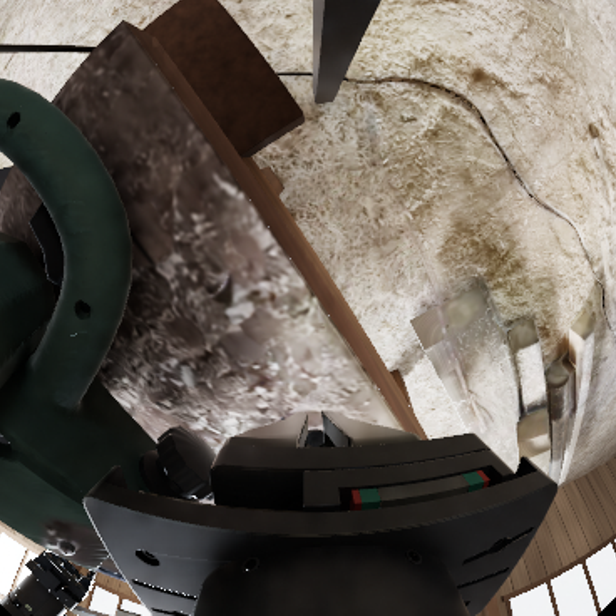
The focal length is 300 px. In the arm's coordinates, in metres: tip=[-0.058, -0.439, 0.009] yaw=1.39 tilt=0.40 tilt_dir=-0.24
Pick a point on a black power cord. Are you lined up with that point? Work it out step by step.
Black power cord: at (72, 49)
Where the gripper would land: (314, 394)
Error right in the picture ≈ -0.259 m
Error up in the picture ≈ 0.277 m
Picture right, in the arm's axes = (cos(yaw), sin(yaw)) = (cos(1.39), sin(1.39)) = (0.180, 0.984)
Picture up, in the arm's axes = (-sin(yaw), cos(yaw)) = (-0.984, 0.180)
Move = error right × picture right + error up × picture up = -0.259 × (0.180, 0.984) + 0.277 × (-0.984, 0.180) = (-0.319, -0.205) m
Goal = tip + move = (-0.058, -0.439) + (-0.319, -0.205) = (-0.377, -0.644) m
Length of the move = √((-0.319)² + (-0.205)²) = 0.379 m
Lined up (within 0.02 m)? 0.379 ≥ 0.02, so no
